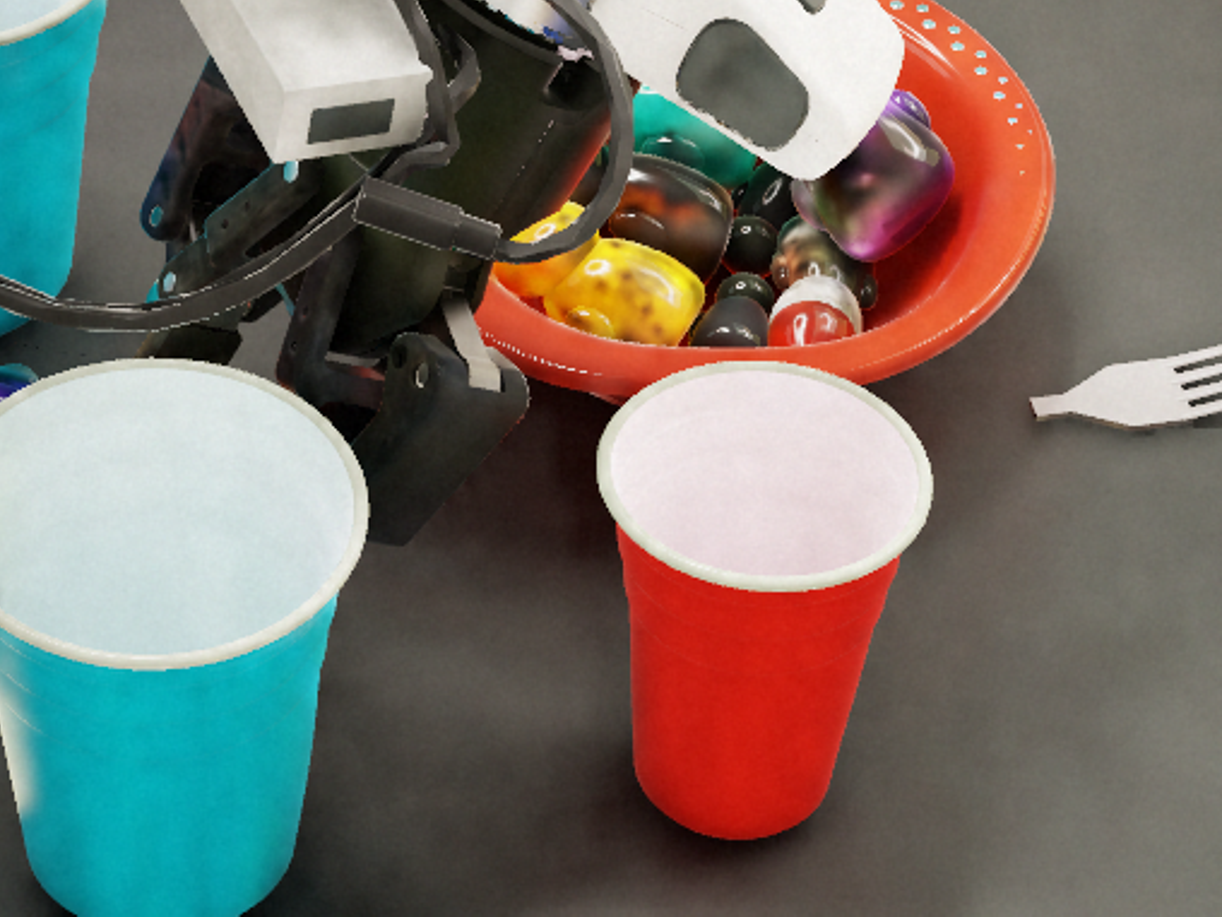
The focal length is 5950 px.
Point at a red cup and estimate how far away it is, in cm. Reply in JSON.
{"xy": [701, 458], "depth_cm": 141.0}
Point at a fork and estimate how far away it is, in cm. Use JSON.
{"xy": [1139, 403], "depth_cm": 153.5}
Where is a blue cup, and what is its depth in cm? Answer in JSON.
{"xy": [80, 549], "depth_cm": 138.6}
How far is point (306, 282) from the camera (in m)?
1.410
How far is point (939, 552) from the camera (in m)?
1.496
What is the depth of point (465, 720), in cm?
144.6
